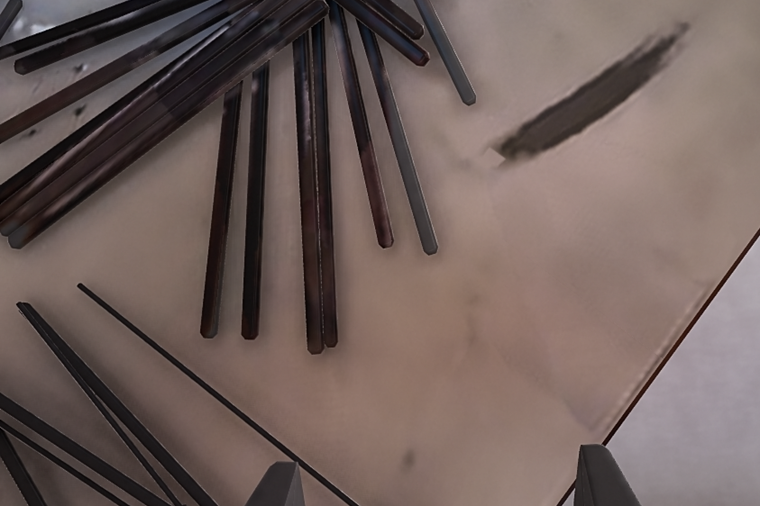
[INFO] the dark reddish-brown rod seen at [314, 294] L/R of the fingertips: left
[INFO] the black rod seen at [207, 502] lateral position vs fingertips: left by 58 millimeters
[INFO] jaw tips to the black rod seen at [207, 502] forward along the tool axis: 66 millimeters
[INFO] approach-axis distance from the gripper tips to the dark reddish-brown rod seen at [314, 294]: 102 millimeters
